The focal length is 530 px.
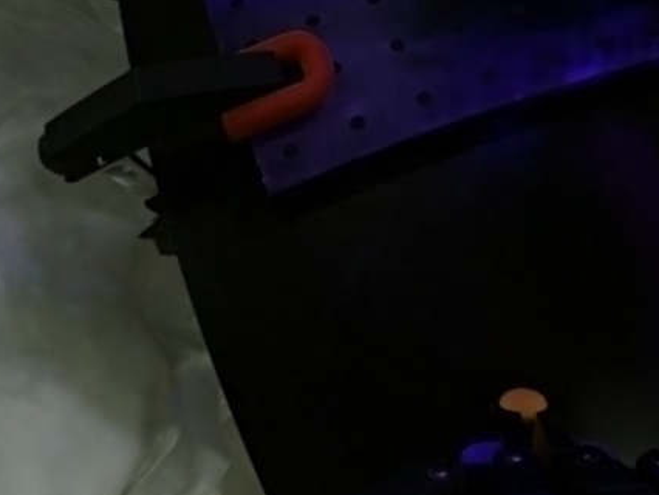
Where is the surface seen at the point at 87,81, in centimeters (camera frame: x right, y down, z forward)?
(-26.0, -17.9, 50.9)

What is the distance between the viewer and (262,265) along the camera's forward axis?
0.19m

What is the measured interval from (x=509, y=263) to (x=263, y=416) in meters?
0.10

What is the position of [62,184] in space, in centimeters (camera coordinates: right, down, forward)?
(-21.2, -5.3, 38.3)

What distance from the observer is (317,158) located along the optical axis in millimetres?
181

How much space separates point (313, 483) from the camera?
0.17m

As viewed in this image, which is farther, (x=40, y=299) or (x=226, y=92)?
(x=40, y=299)

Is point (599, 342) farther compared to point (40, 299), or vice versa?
point (40, 299)

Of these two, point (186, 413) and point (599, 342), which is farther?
point (186, 413)

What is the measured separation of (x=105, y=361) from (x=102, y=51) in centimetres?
43.5

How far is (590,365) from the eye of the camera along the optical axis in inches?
6.40

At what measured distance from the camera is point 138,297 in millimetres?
382

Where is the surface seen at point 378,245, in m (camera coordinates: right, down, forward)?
(0.017, -0.001, 0.183)

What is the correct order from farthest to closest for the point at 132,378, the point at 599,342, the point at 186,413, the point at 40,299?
the point at 186,413
the point at 132,378
the point at 40,299
the point at 599,342

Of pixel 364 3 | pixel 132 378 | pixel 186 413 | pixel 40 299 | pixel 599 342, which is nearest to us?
pixel 599 342

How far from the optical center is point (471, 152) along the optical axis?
0.608ft

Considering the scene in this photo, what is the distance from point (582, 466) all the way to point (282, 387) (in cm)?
10.6

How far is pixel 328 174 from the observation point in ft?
0.60

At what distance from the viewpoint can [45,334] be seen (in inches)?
10.58

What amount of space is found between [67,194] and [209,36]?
227mm

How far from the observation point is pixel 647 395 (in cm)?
15.7

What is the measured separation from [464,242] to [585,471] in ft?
0.31

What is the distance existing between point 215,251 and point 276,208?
0.03 m
